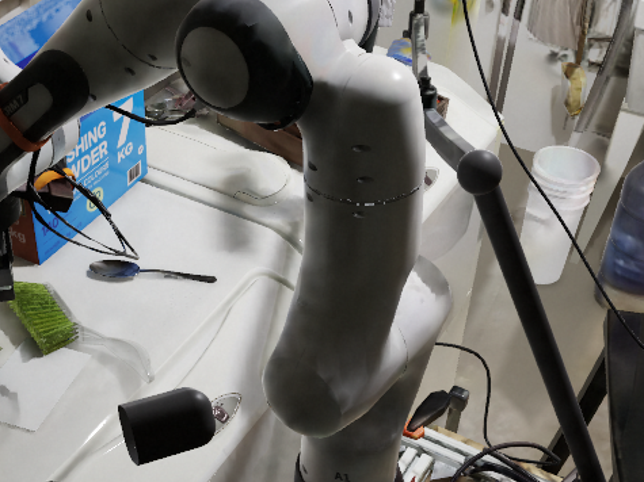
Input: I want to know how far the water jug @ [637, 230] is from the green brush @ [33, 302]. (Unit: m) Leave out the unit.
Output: 1.85
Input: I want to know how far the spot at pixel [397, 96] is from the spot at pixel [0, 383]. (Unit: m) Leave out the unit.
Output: 0.73
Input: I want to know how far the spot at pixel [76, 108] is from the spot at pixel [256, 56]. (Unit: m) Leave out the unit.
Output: 0.25
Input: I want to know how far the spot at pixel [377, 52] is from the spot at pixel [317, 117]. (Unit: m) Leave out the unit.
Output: 1.32
